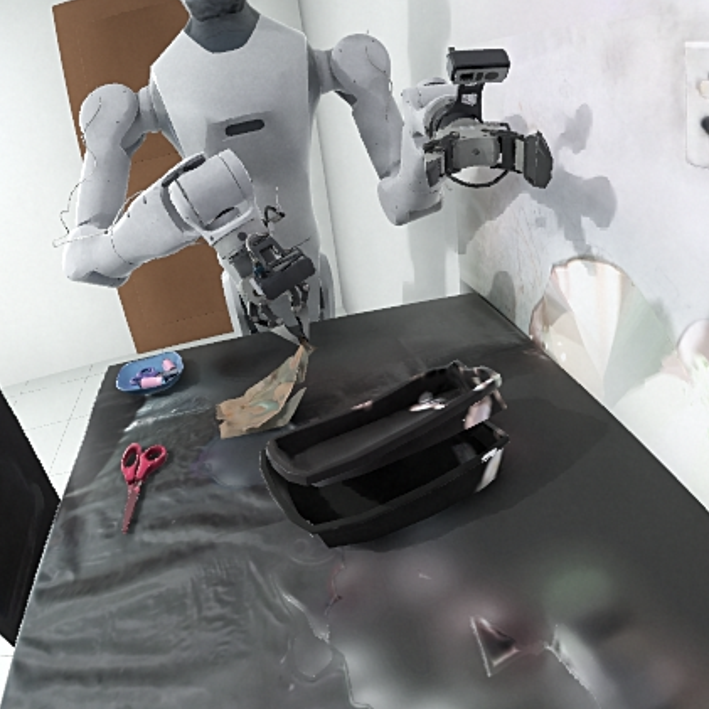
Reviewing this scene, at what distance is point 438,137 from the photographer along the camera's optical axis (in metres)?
0.582

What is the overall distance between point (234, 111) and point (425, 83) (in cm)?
32.6

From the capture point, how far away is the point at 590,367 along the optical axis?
69.5 centimetres

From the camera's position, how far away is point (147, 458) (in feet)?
2.213

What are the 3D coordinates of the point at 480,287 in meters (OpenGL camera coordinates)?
(0.258, 0.138, -1.038)

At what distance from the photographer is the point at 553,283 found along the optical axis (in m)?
0.755

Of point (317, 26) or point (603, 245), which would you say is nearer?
point (603, 245)

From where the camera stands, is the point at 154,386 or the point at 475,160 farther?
the point at 154,386

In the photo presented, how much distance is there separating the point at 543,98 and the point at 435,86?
0.504 ft

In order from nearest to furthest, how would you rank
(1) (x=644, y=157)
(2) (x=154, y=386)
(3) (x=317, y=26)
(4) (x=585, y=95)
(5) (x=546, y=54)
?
1. (1) (x=644, y=157)
2. (4) (x=585, y=95)
3. (5) (x=546, y=54)
4. (2) (x=154, y=386)
5. (3) (x=317, y=26)

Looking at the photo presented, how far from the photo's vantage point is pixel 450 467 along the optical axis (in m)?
0.594

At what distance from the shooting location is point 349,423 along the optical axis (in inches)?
24.34

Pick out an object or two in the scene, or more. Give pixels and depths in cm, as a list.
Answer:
- black container (384, 490): 57.4 cm
- red scissors (142, 472): 63.7 cm
- blue dish (123, 374): 88.6 cm

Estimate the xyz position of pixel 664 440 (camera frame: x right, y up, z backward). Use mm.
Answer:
(375, -98, -547)

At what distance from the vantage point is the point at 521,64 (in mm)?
670

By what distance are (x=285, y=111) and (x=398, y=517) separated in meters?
0.698

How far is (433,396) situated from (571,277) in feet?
0.891

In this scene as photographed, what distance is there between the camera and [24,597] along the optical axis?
2.004 ft
